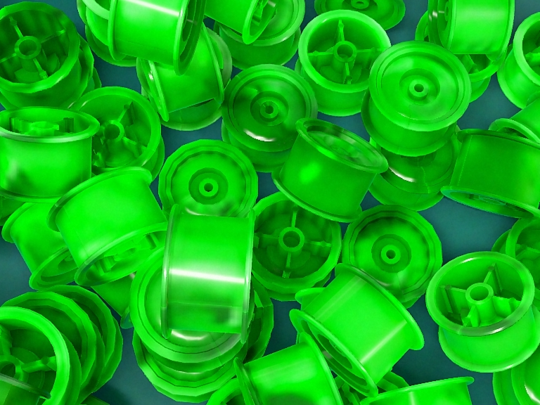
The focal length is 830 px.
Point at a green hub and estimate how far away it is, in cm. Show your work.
Pixel: (198, 288)
Edge pixels: (202, 331), (210, 215)
Size in the image = sqrt((210 - 202)^2 + (331 - 215)^2) = 116 px
True size ≈ 2.8 cm
Depth = focal length * true size / size in the image = 830 * 2.8 / 116 = 20.0 cm
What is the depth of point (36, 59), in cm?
27.0
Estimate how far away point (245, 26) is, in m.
0.275
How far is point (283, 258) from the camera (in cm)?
28.2
